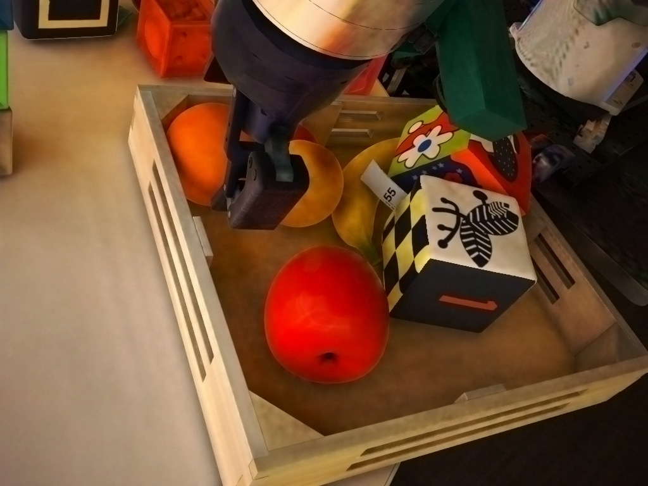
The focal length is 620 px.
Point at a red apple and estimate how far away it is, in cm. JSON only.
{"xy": [350, 313], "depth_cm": 33.3}
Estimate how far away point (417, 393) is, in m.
0.405
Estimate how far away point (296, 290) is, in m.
0.343
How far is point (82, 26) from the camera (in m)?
0.520
